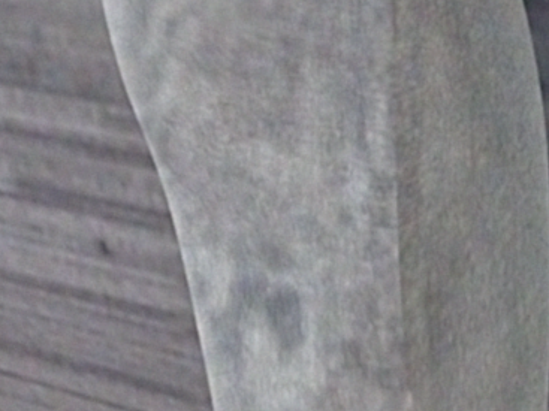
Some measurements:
the light grey cloth seen at [323, 313] to pixel [32, 314] straight line:
680 mm.
larger camera distance pixel [32, 314] or pixel [293, 178]:
Pixel [32, 314].
range to pixel [379, 76]:
170 mm.
depth at the light grey cloth seen at [323, 313]:
214 mm.
pixel [12, 14] camera depth:
707 mm.
distance pixel [97, 175] to pixel [44, 27]:
117 mm.
pixel [97, 175] depth value:
736 mm.
